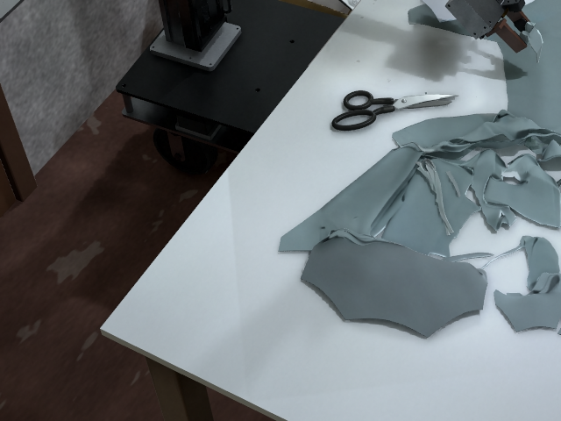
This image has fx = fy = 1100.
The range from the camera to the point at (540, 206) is 1.8 m.
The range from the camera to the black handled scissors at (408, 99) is 2.0 m.
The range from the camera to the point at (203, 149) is 3.0 m.
